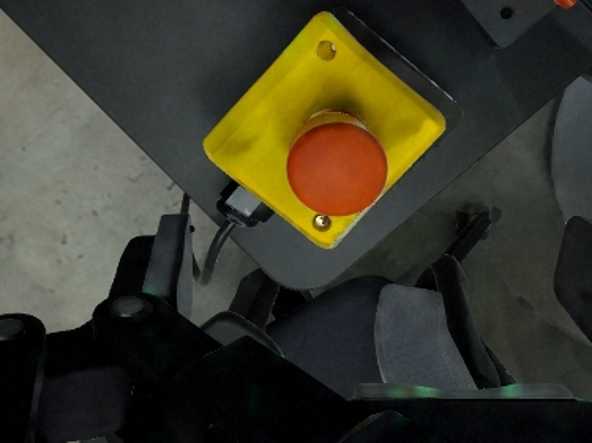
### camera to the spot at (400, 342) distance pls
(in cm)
69.9 cm.

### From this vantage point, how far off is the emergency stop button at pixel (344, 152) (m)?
0.247 m.

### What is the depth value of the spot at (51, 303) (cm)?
123.6 cm.

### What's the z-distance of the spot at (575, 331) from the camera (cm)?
131.4 cm.

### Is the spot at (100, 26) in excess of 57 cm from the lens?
No.

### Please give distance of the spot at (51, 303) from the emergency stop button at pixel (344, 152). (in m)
1.107 m.

